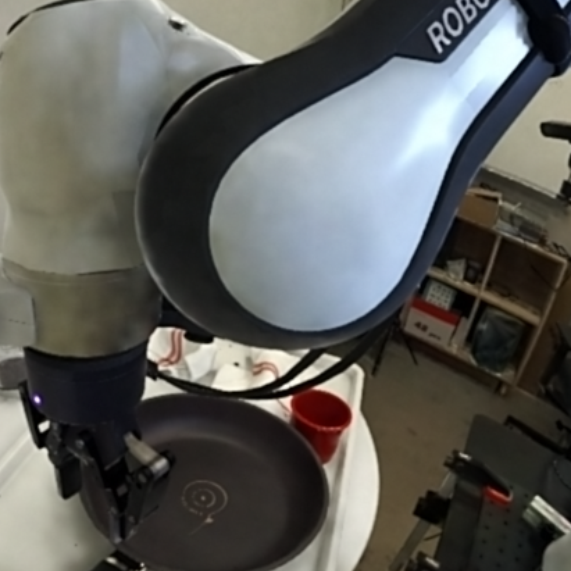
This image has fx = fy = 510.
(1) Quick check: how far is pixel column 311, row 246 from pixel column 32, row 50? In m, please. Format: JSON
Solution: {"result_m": 0.146}
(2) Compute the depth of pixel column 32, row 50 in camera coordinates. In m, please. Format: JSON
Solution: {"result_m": 0.183}
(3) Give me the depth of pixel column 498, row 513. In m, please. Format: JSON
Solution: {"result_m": 0.569}
